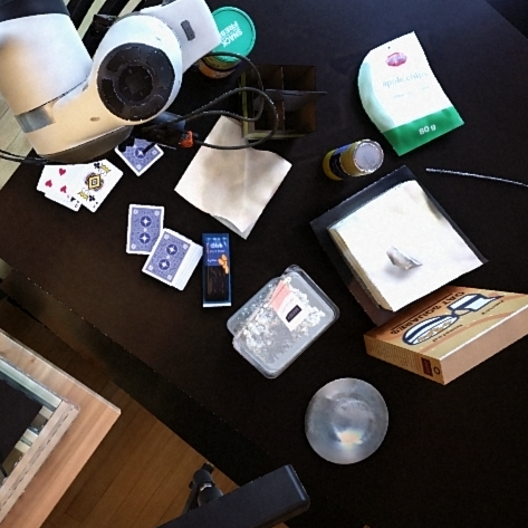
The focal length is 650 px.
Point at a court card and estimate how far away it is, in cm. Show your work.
Location: (86, 185)
Endpoints: (79, 202), (109, 162)
Size in the image = √((109 - 79)² + (202 - 162)²) = 50 px
Physical size ≈ 9.0 cm
Depth = focal length · physical size / size in the image = 650 · 9.0 / 50 = 117.0 cm
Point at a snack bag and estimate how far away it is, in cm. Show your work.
Location: (426, 115)
Endpoints: (376, 48), (428, 141)
Size in the image = √((428 - 376)² + (141 - 48)²) = 107 px
Physical size ≈ 20.2 cm
Depth = focal length · physical size / size in the image = 650 · 20.2 / 107 = 122.7 cm
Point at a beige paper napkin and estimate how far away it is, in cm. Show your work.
Location: (212, 190)
Endpoints: (195, 155), (268, 201)
Size in the image = √((268 - 195)² + (201 - 155)²) = 86 px
Physical size ≈ 16.1 cm
Depth = focal length · physical size / size in the image = 650 · 16.1 / 86 = 121.7 cm
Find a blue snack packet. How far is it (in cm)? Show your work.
Location: (218, 269)
Endpoints: (215, 233), (217, 305)
Size in the image = √((217 - 215)² + (305 - 233)²) = 72 px
Physical size ≈ 13.4 cm
Depth = focal length · physical size / size in the image = 650 · 13.4 / 72 = 121.0 cm
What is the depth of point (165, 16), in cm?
68.9
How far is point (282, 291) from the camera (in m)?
1.15
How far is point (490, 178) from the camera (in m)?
1.26
